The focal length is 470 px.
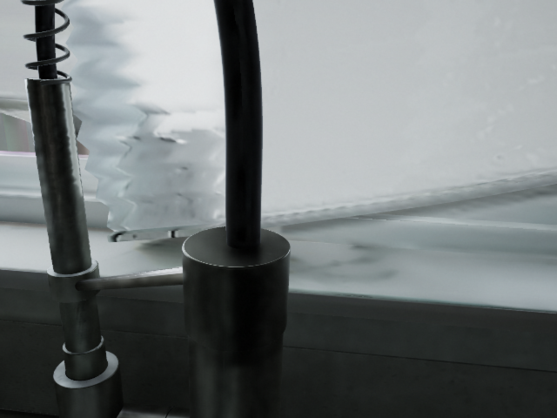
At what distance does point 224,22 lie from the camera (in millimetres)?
120

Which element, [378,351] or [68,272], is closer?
[68,272]

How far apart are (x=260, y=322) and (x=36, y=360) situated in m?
0.408

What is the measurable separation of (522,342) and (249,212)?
34.0 cm

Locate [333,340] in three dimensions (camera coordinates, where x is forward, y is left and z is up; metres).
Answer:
(0.402, -0.047, -0.113)

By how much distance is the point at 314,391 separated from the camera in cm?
41.8

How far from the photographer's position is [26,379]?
458 mm

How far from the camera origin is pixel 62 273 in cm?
31.8

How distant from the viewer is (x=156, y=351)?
0.428 meters

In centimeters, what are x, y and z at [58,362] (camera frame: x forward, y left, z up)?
(44.6, 21.0, -14.7)

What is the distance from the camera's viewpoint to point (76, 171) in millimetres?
305

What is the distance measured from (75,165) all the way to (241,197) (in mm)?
215

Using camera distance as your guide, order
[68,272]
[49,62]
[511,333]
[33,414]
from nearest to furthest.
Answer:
[49,62] → [68,272] → [511,333] → [33,414]

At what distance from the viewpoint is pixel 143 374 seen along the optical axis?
438 mm

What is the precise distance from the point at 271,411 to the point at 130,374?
33.6 centimetres

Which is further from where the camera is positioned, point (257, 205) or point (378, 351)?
point (378, 351)

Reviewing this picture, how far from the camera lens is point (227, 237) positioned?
13.6cm
